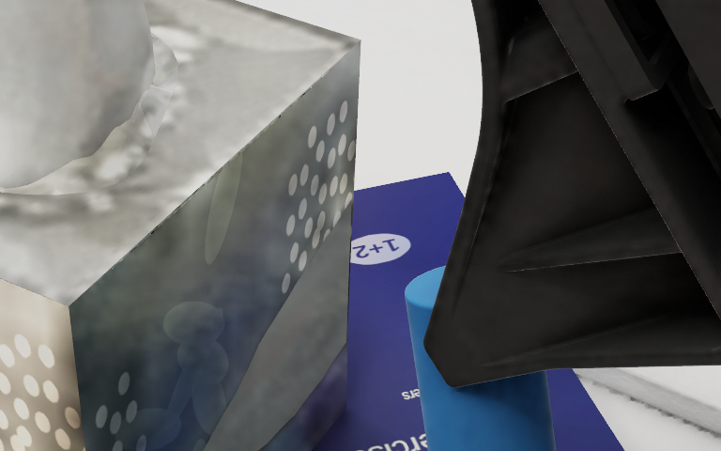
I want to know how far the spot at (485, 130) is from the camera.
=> 28.6 centimetres or so.
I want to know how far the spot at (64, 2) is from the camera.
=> 32.4 centimetres or so.
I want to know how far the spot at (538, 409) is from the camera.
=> 34.5 centimetres or so.
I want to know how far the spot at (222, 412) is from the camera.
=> 39.0 centimetres or so.
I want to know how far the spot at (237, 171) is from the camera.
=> 35.2 centimetres or so.
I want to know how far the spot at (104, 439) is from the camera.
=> 34.0 centimetres or so.
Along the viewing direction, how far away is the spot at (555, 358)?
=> Its depth is about 31.5 centimetres.
